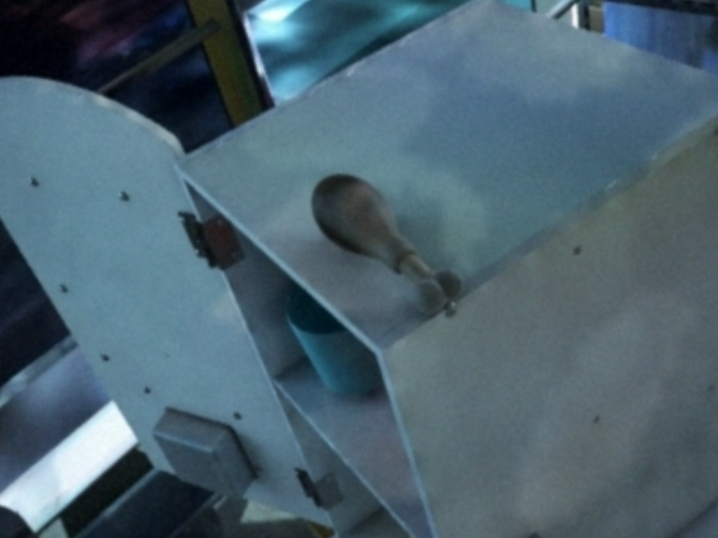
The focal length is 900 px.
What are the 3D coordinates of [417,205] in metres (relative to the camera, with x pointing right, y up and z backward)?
(0.034, 0.037, -0.521)

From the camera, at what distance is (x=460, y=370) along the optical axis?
48.1 cm

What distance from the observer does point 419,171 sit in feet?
1.792

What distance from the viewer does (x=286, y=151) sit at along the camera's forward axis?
598 millimetres

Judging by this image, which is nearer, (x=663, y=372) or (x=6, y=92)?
(x=663, y=372)

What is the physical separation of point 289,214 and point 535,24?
245 millimetres

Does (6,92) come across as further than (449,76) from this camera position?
Yes

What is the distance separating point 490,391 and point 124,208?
0.340 m

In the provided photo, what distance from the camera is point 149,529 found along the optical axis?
2332 mm

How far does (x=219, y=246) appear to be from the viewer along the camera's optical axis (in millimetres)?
663

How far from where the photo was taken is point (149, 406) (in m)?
0.928

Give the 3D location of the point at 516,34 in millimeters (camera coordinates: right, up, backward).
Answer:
(112, 167, -644)

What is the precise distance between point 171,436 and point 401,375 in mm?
485

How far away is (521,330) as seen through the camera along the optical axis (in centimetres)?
49.5

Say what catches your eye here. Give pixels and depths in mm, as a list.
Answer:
- brown toy (358, 223): 473 mm

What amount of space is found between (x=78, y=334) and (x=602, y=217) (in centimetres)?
58.2

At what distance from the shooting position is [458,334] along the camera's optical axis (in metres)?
0.466
